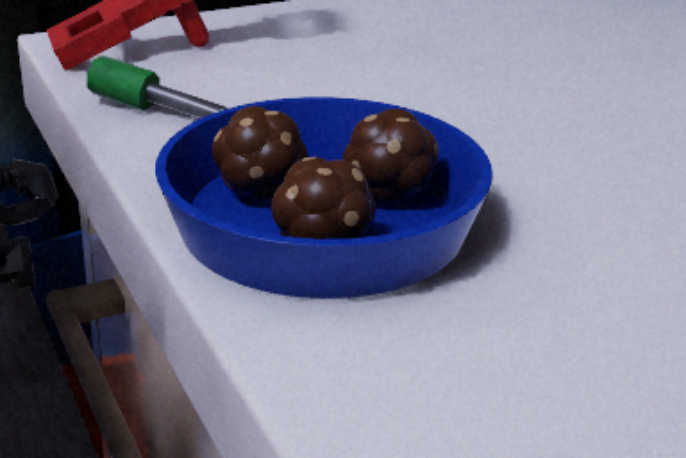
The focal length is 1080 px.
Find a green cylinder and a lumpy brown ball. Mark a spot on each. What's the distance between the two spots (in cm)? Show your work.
Green cylinder: at (124, 83), depth ≈ 42.6 cm
Lumpy brown ball: at (393, 172), depth ≈ 33.9 cm
Gap in the image plane ≈ 10.5 cm
Depth gap = 42.6 − 33.9 = 8.7 cm
Total distance = √(gap in the image plane² + depth gap²) = √(10.5² + 8.7²) = 13.6 cm
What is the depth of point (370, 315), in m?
0.30
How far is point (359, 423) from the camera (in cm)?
26.3
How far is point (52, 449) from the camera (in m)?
0.40
